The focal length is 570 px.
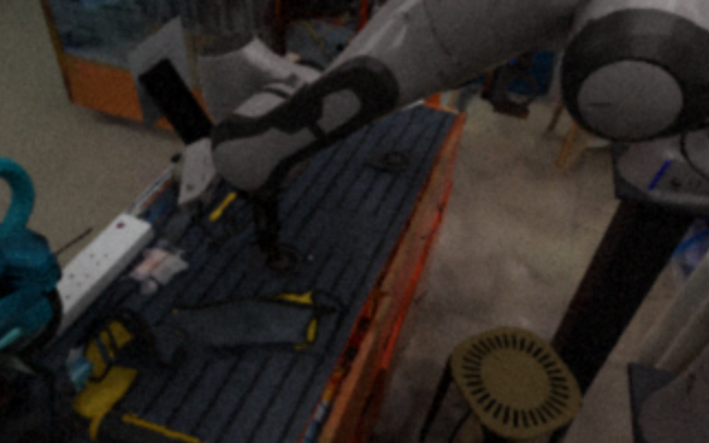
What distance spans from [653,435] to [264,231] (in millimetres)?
580

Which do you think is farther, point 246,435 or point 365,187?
point 365,187

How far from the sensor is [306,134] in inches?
22.26

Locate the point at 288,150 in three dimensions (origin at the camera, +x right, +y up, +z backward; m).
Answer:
(-0.068, 0.074, -0.586)

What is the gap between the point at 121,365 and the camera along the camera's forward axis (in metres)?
0.80

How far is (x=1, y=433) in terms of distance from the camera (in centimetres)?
68.8

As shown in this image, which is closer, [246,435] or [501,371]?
[246,435]

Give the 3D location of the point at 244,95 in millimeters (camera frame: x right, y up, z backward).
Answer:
(-133, 154, -692)

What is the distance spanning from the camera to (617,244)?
127.3 centimetres

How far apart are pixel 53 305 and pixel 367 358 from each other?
420mm

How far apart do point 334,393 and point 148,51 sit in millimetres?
622

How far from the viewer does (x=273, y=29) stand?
126.9 centimetres

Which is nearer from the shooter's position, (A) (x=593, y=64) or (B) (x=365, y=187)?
(A) (x=593, y=64)

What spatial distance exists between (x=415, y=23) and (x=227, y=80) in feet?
0.91

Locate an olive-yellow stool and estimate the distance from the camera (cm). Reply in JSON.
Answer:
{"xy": [510, 404], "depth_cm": 118.3}

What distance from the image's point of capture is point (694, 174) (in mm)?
1110

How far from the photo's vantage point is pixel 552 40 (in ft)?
1.57

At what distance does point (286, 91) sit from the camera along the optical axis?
0.65 metres
